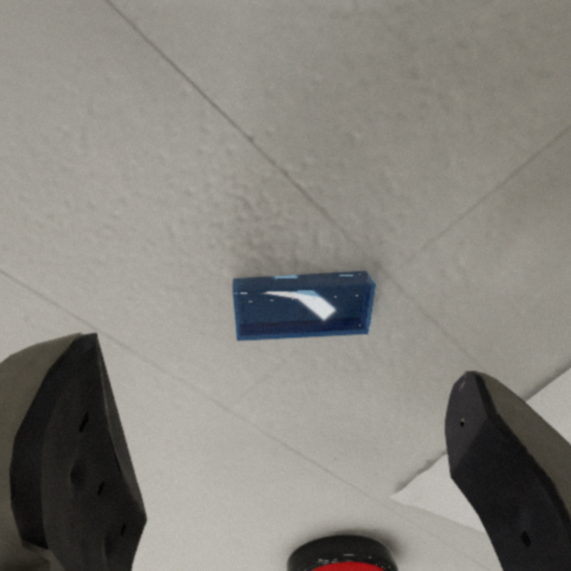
what depth is the blue stamp cap at
around 11.2 centimeters
teleop here, will the blue stamp cap fit between the pads at 1.1 centimeters open?
no
If you measured the blue stamp cap with a tape, what would you get along its longest side?
around 4.8 centimeters
